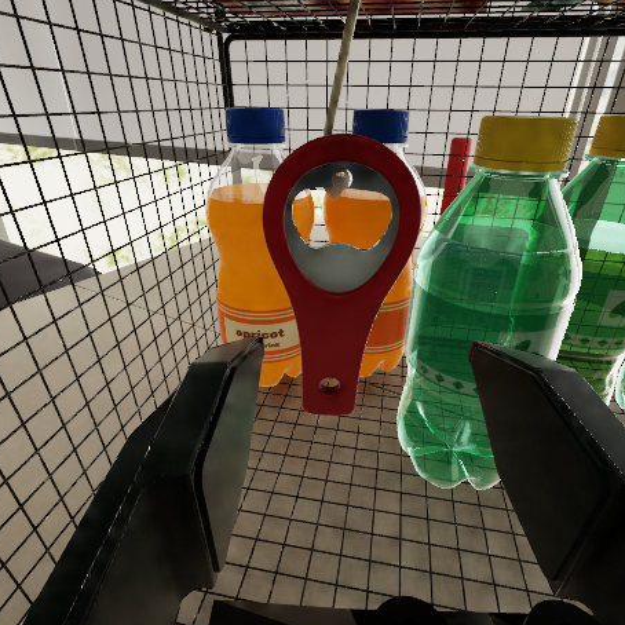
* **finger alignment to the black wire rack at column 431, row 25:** 4.6 cm right / 8.5 cm up
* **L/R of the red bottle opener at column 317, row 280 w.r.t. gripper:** Left
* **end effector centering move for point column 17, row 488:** 16.9 cm left / 12.1 cm down
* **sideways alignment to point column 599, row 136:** 11.0 cm right
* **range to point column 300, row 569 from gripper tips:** 12.3 cm
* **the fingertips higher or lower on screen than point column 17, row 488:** Higher
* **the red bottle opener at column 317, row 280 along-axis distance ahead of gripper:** 3.1 cm
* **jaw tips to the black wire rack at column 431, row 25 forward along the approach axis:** 19.3 cm
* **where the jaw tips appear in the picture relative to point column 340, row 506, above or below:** Above
